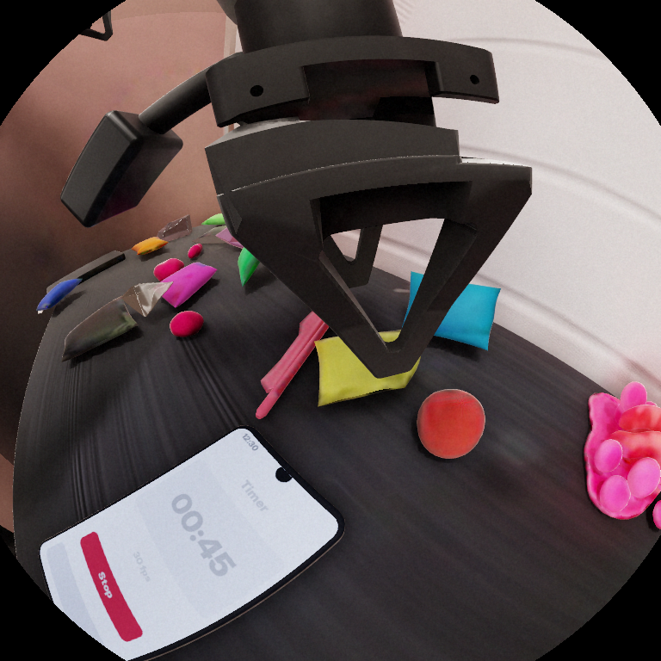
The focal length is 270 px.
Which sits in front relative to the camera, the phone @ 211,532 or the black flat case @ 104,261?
phone
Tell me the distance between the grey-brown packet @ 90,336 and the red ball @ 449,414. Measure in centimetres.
25.2
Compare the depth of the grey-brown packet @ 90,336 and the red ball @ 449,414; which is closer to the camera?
red ball
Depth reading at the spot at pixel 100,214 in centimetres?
6.6
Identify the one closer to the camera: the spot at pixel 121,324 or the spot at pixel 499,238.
spot at pixel 499,238
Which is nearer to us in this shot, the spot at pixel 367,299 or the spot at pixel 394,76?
spot at pixel 394,76
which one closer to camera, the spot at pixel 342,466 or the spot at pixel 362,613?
spot at pixel 362,613
